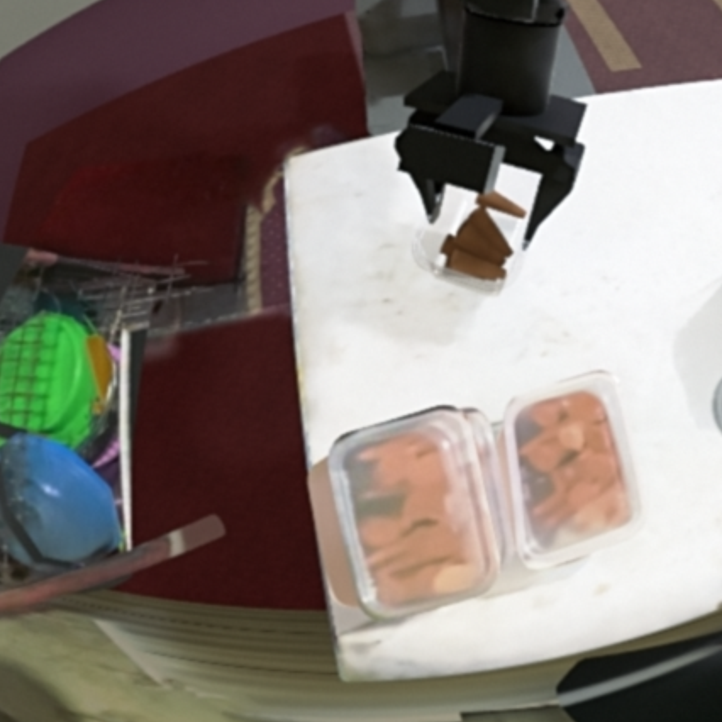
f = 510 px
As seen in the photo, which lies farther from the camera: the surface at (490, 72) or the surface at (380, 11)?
The surface at (380, 11).
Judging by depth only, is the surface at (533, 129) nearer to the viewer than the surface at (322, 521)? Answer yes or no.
Yes.
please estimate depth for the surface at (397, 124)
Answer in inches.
38.1 in.
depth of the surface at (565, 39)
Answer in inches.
36.8 in.
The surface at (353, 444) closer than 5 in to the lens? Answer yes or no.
No.
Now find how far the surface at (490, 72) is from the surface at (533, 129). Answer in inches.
1.5 in.
